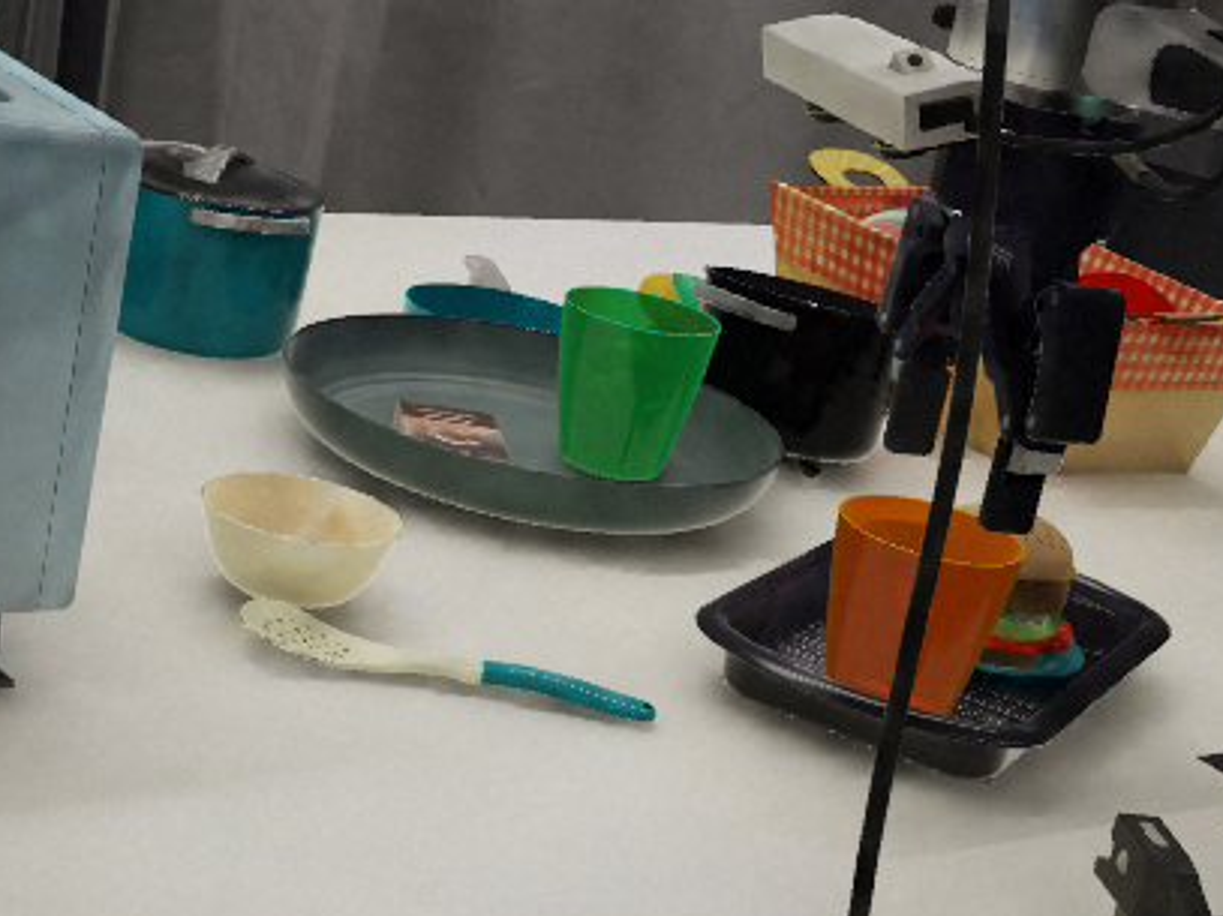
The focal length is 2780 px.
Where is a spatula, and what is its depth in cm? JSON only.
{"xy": [280, 632], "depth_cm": 107.6}
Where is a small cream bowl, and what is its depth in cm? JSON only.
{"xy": [280, 521], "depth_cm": 115.6}
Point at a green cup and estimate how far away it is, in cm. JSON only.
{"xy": [659, 361], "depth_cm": 132.3}
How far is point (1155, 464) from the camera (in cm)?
161.3
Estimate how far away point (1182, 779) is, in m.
1.157
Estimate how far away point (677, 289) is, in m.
1.603
